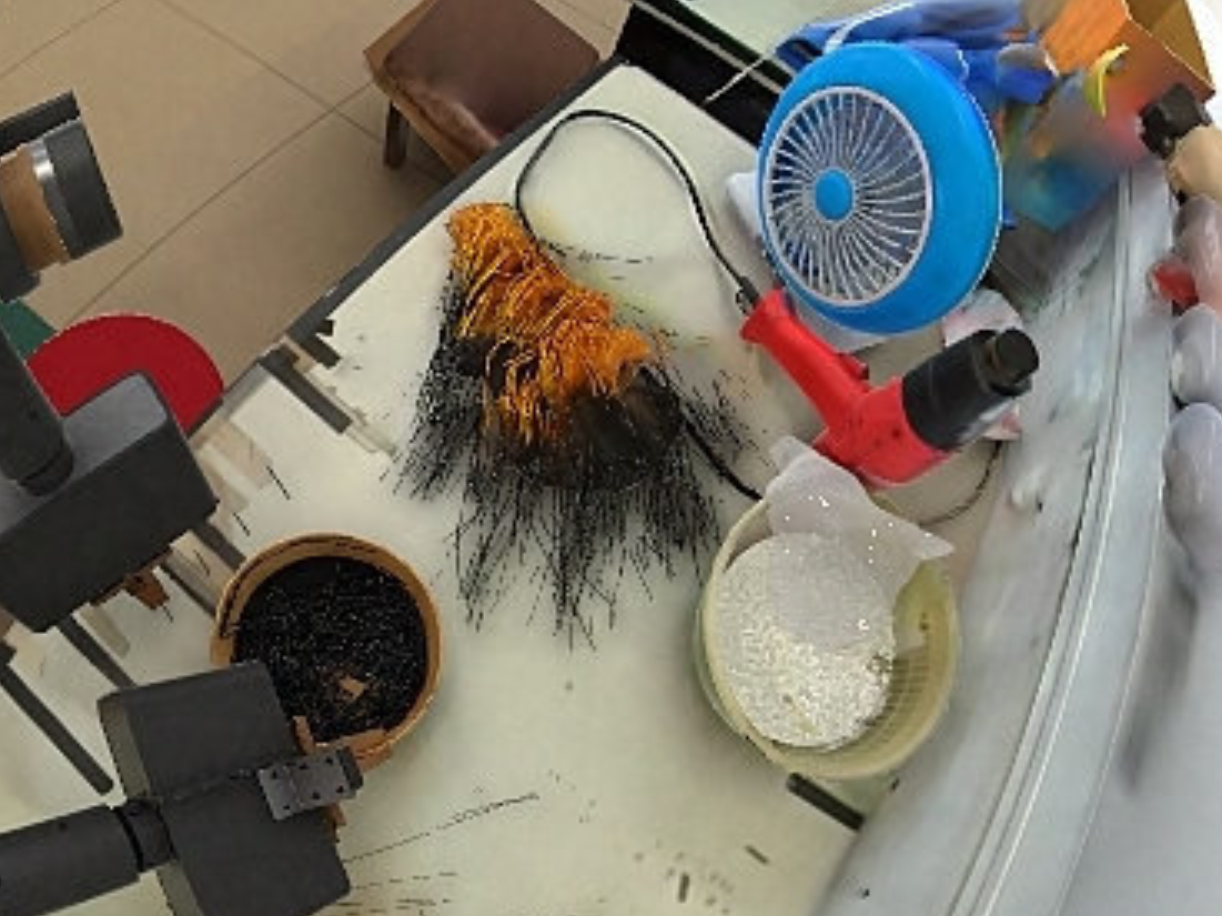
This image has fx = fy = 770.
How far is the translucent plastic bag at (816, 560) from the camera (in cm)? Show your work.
Actual size ≈ 10.9 cm
Edges: (775, 619), (865, 493)
Size in the image = √((865 - 775)² + (619 - 493)²) = 155 px
Distance from the camera = focal length · actual size / size in the image = 770 · 10.9 / 155 = 54.1 cm
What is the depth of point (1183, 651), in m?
0.386
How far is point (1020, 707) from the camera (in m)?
0.449
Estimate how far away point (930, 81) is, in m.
0.498
